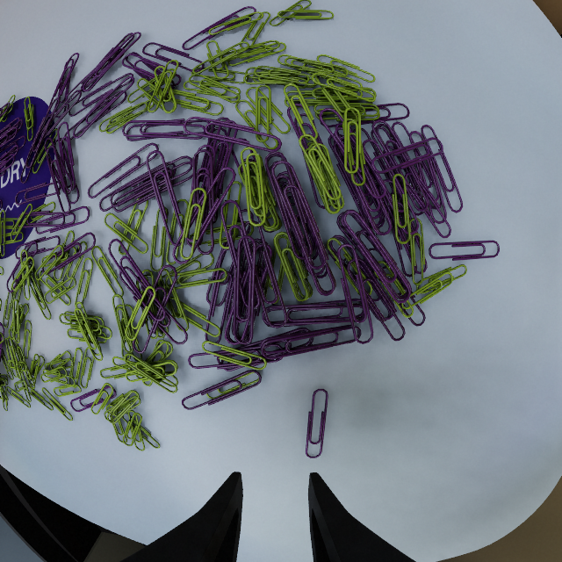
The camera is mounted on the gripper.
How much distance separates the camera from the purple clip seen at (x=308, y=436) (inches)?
roughly 5.7 inches

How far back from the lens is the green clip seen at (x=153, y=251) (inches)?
roughly 5.2 inches

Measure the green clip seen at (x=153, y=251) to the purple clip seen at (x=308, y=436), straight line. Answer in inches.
roughly 5.1 inches

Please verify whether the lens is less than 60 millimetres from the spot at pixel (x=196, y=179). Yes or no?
no

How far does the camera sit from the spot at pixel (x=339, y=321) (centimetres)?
roughly 13.2 centimetres

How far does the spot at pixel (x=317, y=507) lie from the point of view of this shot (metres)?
roughly 0.071 metres

